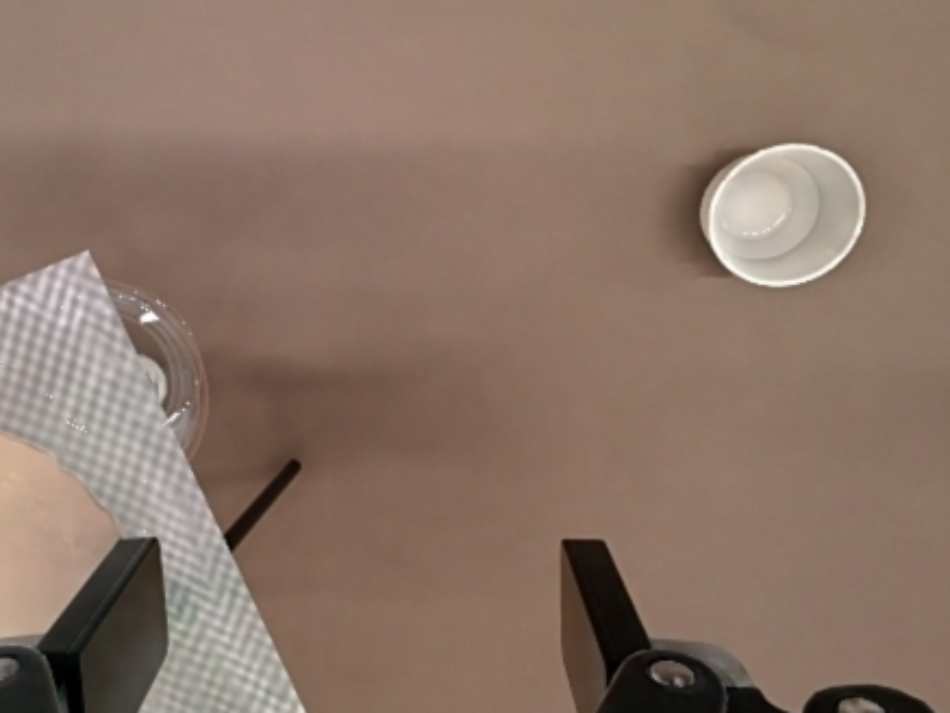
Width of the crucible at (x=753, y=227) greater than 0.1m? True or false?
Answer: false
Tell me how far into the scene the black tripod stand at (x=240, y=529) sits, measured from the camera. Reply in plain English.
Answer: The black tripod stand at (x=240, y=529) is at a depth of 26.5cm.
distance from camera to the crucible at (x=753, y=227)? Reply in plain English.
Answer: The crucible at (x=753, y=227) sits 29.5cm from the camera.
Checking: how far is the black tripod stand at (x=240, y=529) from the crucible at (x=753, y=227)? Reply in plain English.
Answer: The distance of the black tripod stand at (x=240, y=529) from the crucible at (x=753, y=227) is about 18.8cm.
